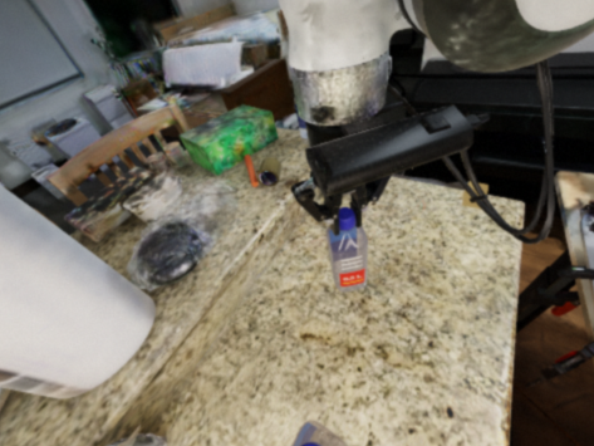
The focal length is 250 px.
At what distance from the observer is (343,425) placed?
390 millimetres

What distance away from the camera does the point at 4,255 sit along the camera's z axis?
0.827ft

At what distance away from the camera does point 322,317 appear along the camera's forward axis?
504 mm

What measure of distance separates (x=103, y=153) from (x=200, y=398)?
2.587 ft

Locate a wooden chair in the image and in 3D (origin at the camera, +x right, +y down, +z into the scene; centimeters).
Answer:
[104, 150], at (-62.4, -23.7, 80.9)

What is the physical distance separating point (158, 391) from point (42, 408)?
0.152 meters

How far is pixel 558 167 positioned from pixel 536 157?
0.313ft

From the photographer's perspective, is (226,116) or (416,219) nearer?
(416,219)

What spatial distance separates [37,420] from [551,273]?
1.252m

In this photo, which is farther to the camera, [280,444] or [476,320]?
[476,320]

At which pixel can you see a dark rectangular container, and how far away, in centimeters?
(109,200), 61.7 centimeters

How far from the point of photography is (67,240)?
0.319 meters

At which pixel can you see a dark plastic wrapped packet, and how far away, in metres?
(163, 249), 0.492 metres

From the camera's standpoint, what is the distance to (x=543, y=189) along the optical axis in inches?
9.33

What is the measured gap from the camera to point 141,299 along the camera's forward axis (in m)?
0.419

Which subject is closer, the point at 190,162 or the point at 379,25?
the point at 379,25

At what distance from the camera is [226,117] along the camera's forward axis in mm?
744

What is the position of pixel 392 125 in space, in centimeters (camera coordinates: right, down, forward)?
(7.8, -8.0, 20.3)

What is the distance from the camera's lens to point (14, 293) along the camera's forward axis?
0.864 ft

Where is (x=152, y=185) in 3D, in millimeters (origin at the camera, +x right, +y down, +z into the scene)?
(-361, -94, 624)

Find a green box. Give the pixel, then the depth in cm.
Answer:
(225,137), 66.2 cm
